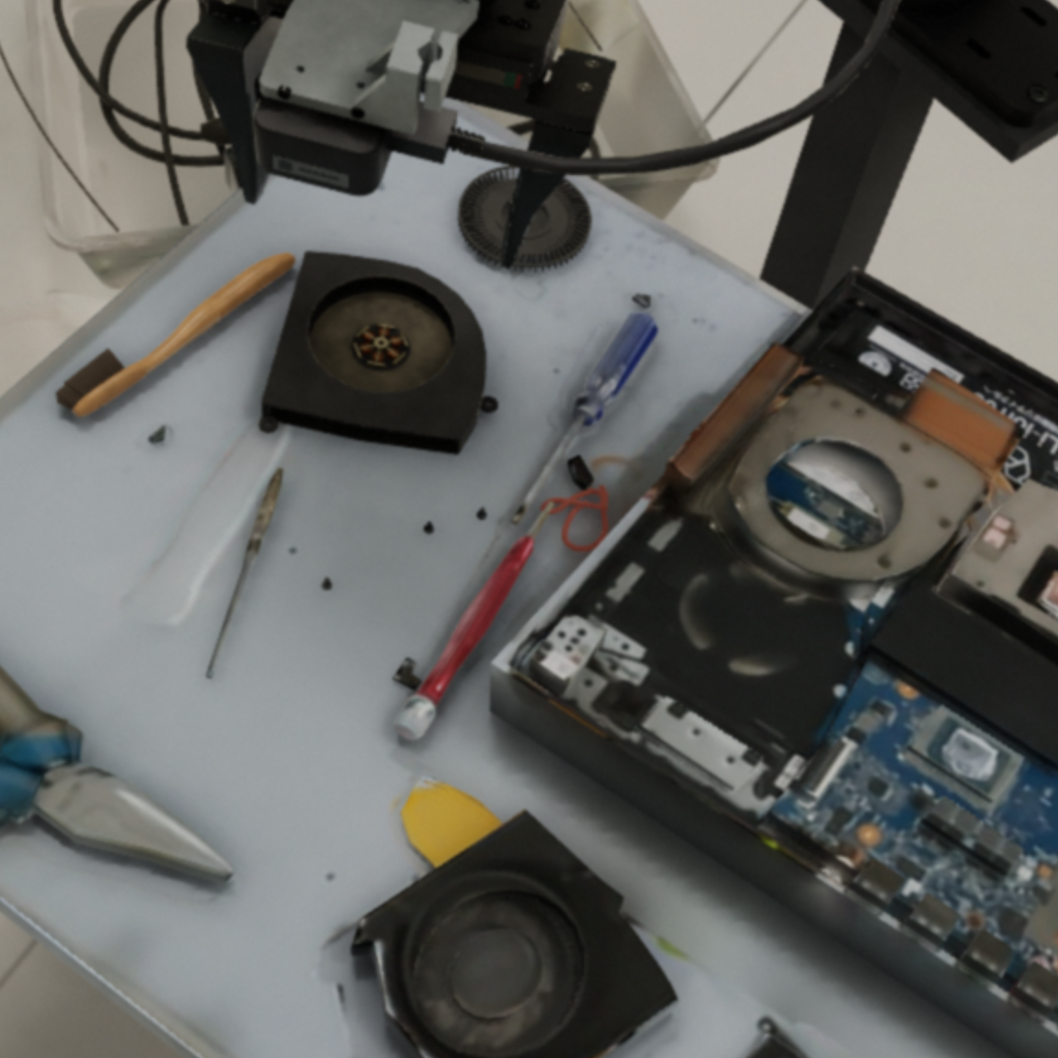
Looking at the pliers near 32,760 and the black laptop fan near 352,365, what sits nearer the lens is the pliers.
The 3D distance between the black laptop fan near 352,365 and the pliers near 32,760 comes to 21.5 centimetres.
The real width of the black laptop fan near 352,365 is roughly 8.5 centimetres.
